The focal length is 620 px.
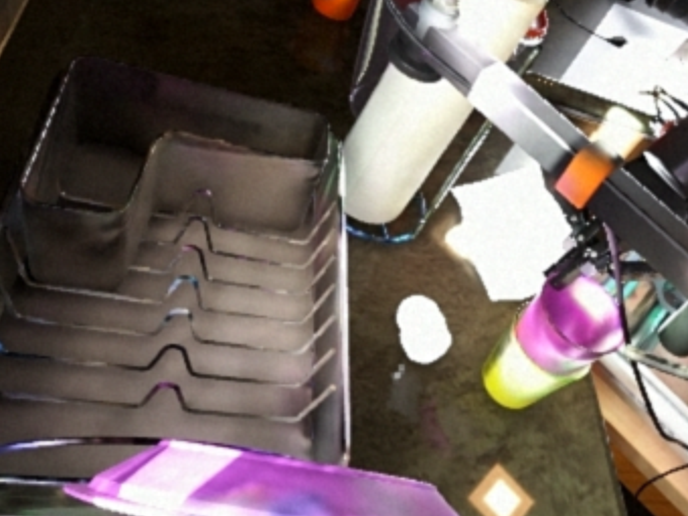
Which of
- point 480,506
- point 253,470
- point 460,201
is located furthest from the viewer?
point 460,201

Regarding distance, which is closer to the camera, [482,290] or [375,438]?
[375,438]

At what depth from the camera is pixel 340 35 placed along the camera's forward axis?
0.860 metres

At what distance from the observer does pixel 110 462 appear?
0.421m

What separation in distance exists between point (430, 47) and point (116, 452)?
322mm

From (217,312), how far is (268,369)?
0.196 ft

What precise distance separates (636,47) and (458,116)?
32.69 inches

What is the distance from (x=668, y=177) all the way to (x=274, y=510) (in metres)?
0.404

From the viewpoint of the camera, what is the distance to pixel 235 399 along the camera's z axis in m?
0.469

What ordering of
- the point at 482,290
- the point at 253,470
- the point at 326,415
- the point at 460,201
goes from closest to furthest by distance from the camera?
1. the point at 253,470
2. the point at 326,415
3. the point at 482,290
4. the point at 460,201

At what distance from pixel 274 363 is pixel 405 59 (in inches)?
10.16

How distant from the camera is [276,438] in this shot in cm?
46.0

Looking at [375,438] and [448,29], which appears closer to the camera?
[448,29]

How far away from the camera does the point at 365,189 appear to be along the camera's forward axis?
624mm

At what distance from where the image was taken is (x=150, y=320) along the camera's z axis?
48.8cm

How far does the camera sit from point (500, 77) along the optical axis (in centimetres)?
32.1

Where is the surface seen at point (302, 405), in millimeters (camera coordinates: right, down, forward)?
(-30, 114, 481)

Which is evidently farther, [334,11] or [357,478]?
[334,11]

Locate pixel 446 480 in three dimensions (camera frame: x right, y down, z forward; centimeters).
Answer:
(8.9, 19.3, 52.3)

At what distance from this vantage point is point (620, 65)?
3.590 ft

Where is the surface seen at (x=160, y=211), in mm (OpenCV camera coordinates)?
(-150, -38, 549)

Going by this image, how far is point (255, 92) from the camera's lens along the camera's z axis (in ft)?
2.426

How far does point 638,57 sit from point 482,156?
0.568 meters
